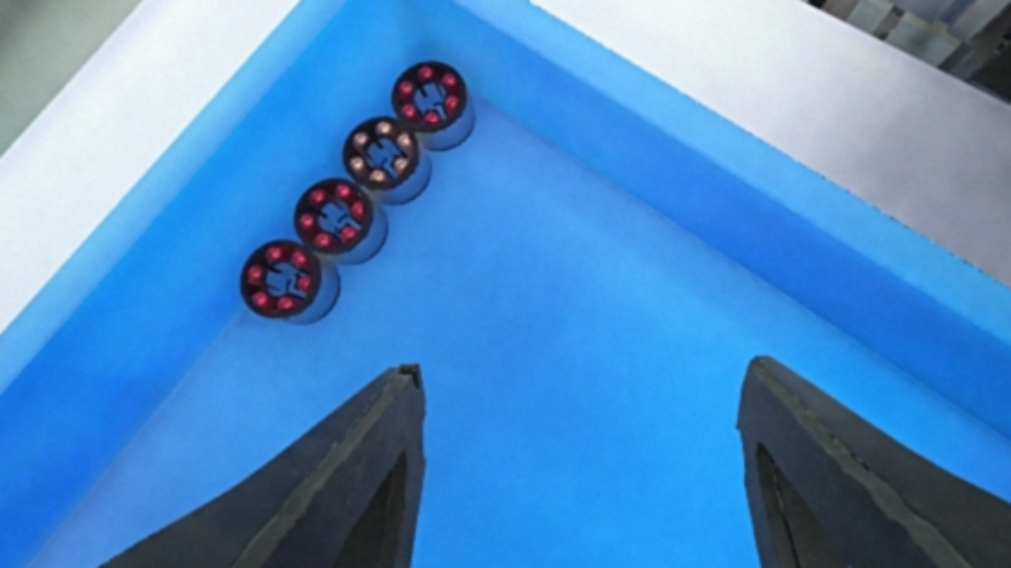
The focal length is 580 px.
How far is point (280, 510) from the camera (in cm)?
5.8
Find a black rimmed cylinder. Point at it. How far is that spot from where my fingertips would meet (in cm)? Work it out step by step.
Where the fingertips would meet: pixel (578, 391), depth: about 9.9 cm
Black rimmed cylinder: pixel (458, 105), depth: about 26.6 cm
Ahead = object depth - fingertip depth = 26.6 - 9.9 = 16.7 cm
Right of the fingertips: about -4.5 cm
Down from the fingertips: about -9.2 cm
Distance = sqrt(ahead^2 + right^2 + down^2) = sqrt(16.7^2 + (-4.5)^2 + (-9.2)^2) = 19.6 cm
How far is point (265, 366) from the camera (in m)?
0.269
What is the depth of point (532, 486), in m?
0.248
